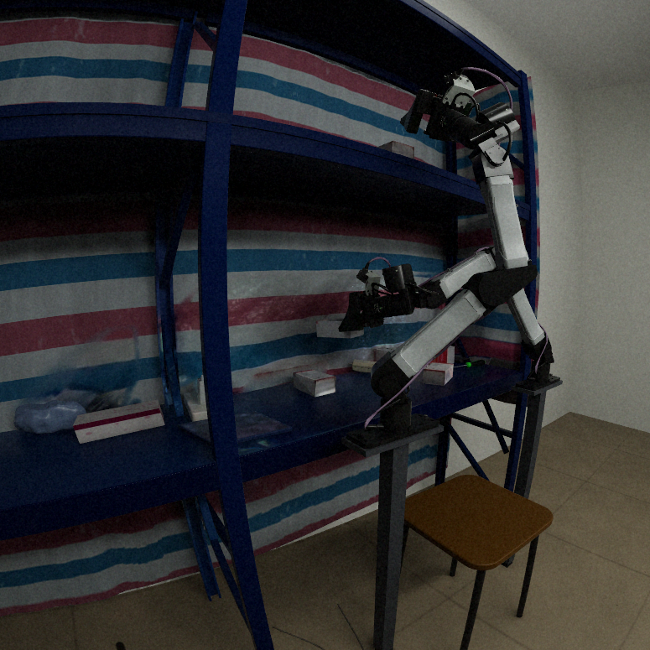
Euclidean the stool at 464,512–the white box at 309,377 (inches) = 22
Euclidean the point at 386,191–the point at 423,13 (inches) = 23
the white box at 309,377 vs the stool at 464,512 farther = white box
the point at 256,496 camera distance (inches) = 46
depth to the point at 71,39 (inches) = 28
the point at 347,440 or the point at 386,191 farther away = point at 386,191
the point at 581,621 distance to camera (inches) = 30
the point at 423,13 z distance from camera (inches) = 33
